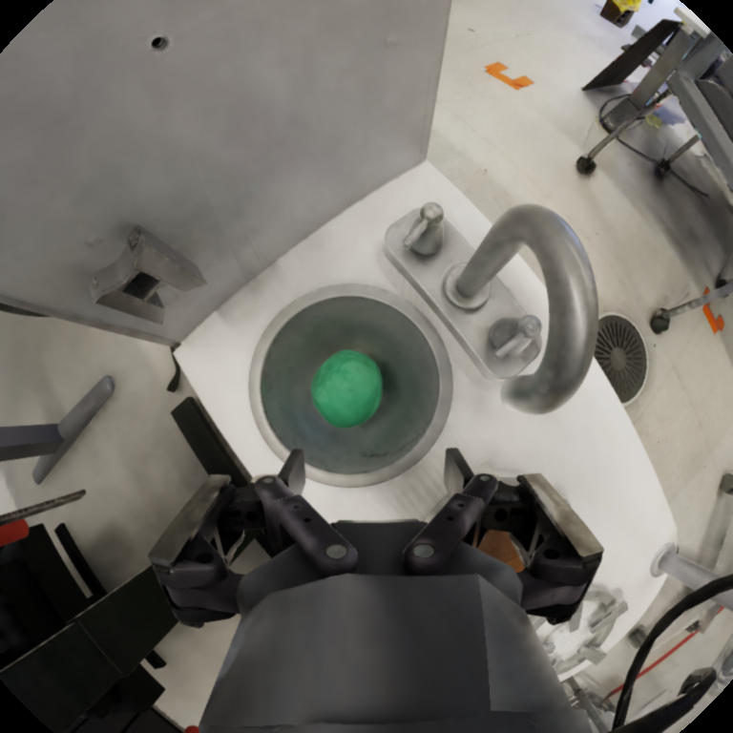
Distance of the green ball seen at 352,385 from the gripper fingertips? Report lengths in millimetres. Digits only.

84

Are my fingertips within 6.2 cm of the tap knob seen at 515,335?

no

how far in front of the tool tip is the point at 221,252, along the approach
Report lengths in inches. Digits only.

1.8

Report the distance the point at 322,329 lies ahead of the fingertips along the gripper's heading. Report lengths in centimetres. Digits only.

12.8

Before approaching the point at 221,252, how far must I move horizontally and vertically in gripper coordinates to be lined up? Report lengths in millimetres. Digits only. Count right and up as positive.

-108, 129

